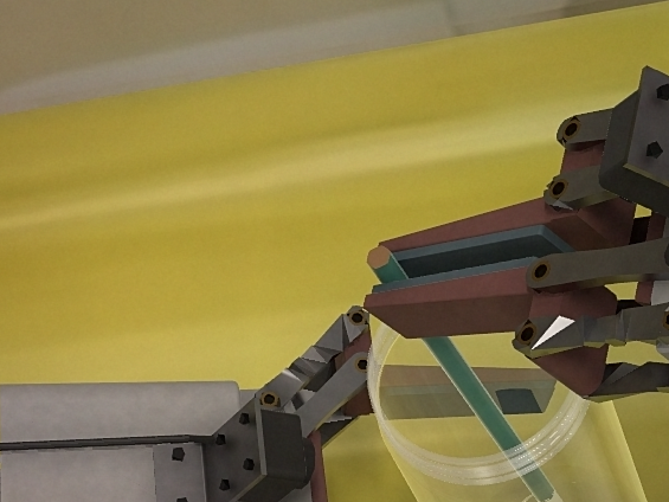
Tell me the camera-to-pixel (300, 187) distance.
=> Approx. 0.909 m.
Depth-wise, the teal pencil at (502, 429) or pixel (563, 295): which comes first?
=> Pixel (563, 295).
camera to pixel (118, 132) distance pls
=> Approx. 0.946 m.
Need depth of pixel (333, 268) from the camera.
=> Approx. 0.887 m.
